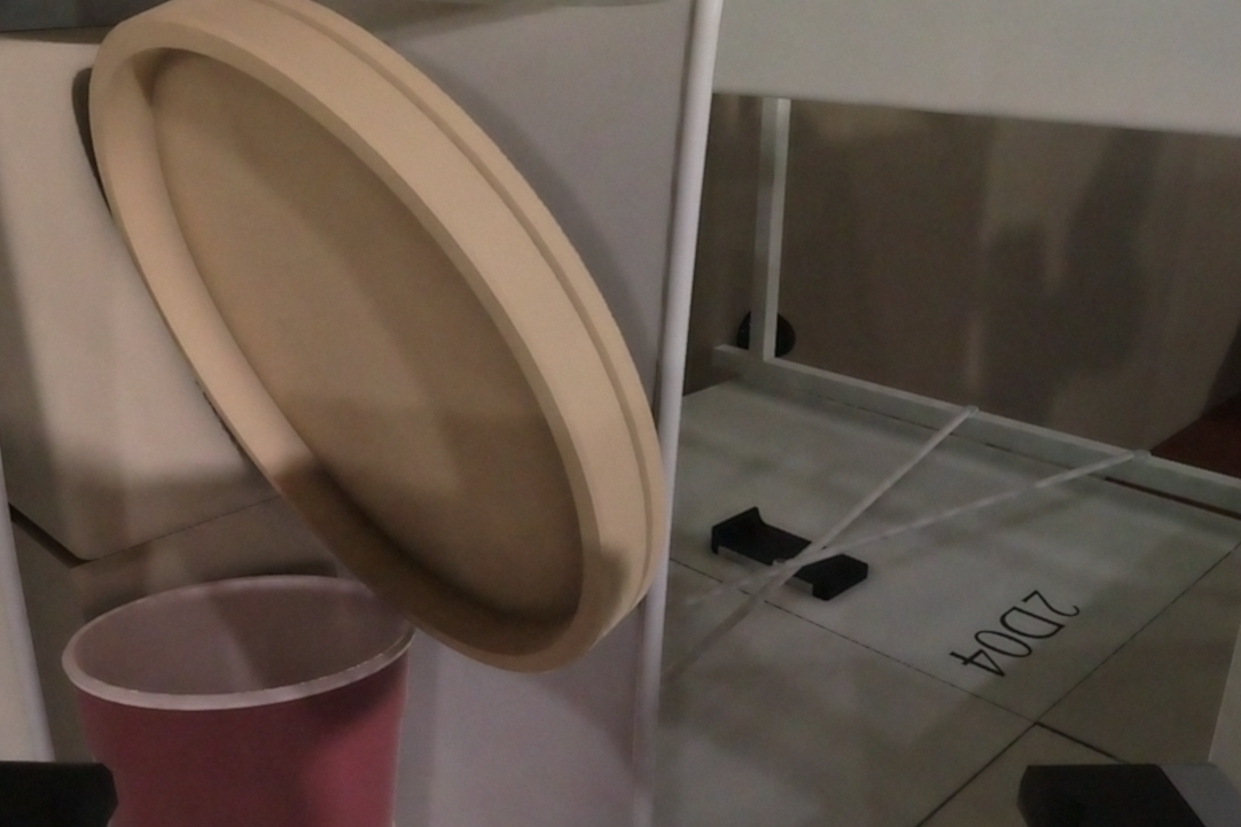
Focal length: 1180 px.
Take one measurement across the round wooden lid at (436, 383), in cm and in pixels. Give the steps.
Physical size ≈ 13.8 cm
Edge pixels: (154, 7), (616, 623)
Apparent size = √((616 − 154)² + (623 − 7)²) = 770 px
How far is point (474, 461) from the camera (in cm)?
24.9
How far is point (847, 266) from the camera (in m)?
1.39
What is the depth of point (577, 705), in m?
0.29
